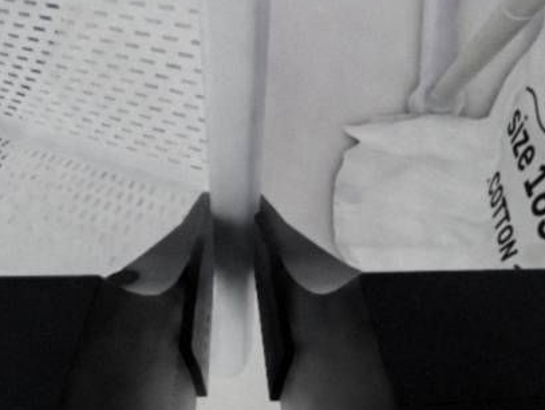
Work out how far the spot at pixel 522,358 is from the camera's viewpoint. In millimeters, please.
Around 35 millimeters.

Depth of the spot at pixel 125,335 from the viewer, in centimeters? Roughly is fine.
Around 4 centimeters.

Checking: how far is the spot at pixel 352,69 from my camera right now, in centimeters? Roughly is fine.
Around 44 centimeters.

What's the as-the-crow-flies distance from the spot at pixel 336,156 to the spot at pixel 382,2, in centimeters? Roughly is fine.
Around 21 centimeters.

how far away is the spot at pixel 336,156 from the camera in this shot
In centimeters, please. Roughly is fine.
Around 43 centimeters.

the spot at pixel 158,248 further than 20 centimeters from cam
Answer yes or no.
No.

